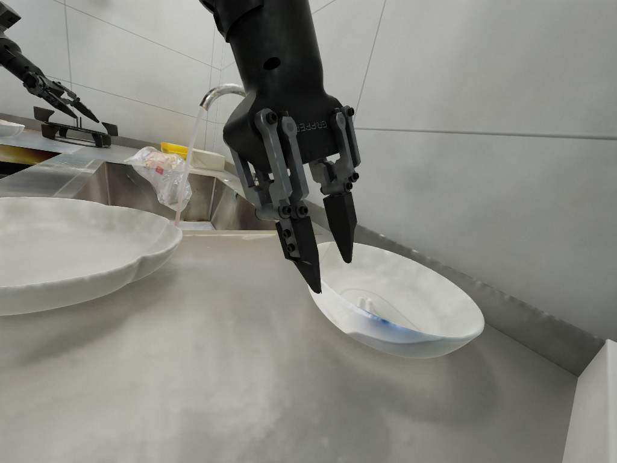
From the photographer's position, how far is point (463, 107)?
340 millimetres

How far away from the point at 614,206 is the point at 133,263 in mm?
467

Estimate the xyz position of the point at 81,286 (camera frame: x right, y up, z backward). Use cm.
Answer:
(-16.1, -3.9, -15.8)

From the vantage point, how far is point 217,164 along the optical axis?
1130mm

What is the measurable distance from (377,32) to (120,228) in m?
0.59

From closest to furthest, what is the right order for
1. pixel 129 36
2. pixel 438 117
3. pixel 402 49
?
pixel 438 117
pixel 402 49
pixel 129 36

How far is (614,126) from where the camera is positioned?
231 millimetres

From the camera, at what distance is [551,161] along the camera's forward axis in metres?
0.27

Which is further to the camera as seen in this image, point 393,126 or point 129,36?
point 129,36

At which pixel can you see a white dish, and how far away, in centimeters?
(7,129), 71.7 centimeters

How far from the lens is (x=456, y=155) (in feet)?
1.14

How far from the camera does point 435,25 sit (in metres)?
0.37

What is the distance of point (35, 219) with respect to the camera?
0.847ft

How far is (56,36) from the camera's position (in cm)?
98.7

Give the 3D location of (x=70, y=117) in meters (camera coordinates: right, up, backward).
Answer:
(-1.167, 0.558, -1.098)

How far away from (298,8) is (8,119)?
5.368 ft

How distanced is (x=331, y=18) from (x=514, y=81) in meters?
0.50

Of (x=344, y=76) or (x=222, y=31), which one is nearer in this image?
(x=222, y=31)
